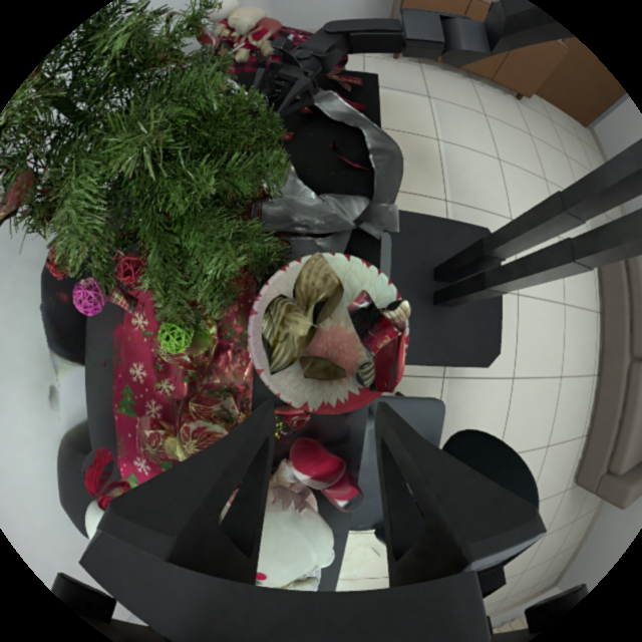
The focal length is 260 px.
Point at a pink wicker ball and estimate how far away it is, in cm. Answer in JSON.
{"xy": [96, 296], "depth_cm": 22.2}
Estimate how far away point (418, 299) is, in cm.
93.4
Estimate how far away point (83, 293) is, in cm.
21.1
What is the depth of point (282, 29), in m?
0.55
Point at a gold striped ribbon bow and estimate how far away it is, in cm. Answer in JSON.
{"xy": [283, 315], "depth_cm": 22.2}
